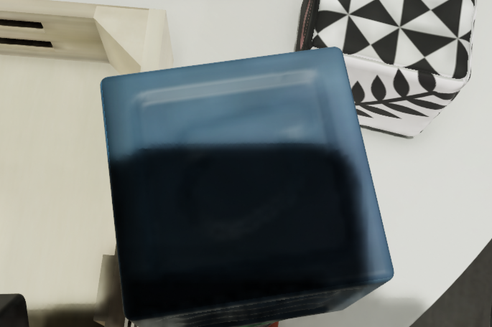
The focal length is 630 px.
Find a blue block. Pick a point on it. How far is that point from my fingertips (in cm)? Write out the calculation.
Where the fingertips would meet: pixel (261, 316), depth ~ 11.0 cm
Blue block: pixel (227, 177), depth ~ 12.8 cm
Forward = object depth - fingertip depth = 12.8 - 11.0 = 1.8 cm
Right of the fingertips ~ -0.6 cm
Down from the fingertips ~ -2.5 cm
Distance = sqrt(forward**2 + right**2 + down**2) = sqrt(1.8**2 + (-0.6)**2 + (-2.5)**2) = 3.1 cm
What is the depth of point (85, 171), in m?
0.350
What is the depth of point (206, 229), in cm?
12.5
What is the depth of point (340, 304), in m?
0.154
